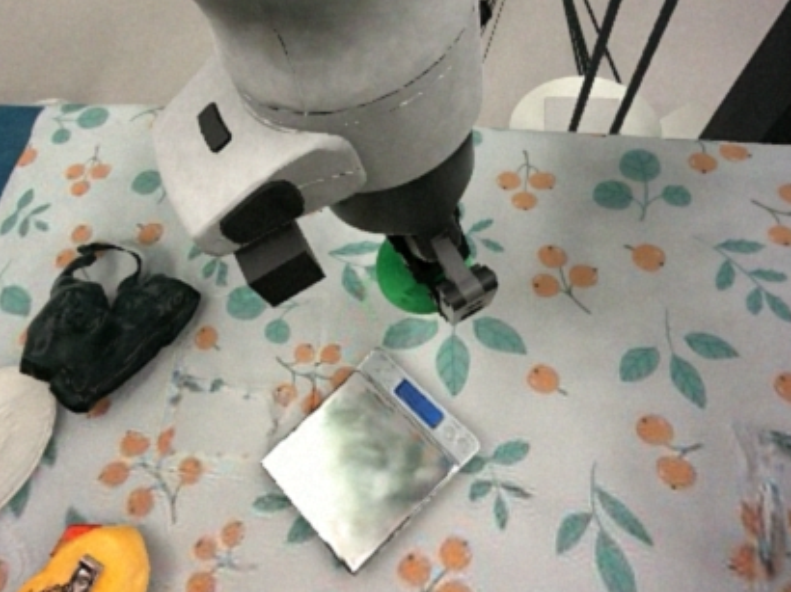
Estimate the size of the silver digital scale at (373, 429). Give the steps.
Physical size ≈ 12.2 cm
Edge pixels: (307, 520), (431, 395)
Apparent size = √((431 − 307)² + (520 − 395)²) = 176 px
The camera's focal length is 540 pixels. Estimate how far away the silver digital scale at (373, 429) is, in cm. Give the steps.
Depth = focal length × physical size ÷ apparent size = 540 × 12.2 ÷ 176 = 37.4 cm
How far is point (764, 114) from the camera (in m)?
0.619
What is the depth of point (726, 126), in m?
0.724
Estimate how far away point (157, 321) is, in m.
0.449
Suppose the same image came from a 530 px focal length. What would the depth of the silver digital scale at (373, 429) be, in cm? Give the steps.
Depth = focal length × physical size ÷ apparent size = 530 × 12.2 ÷ 176 = 36.7 cm
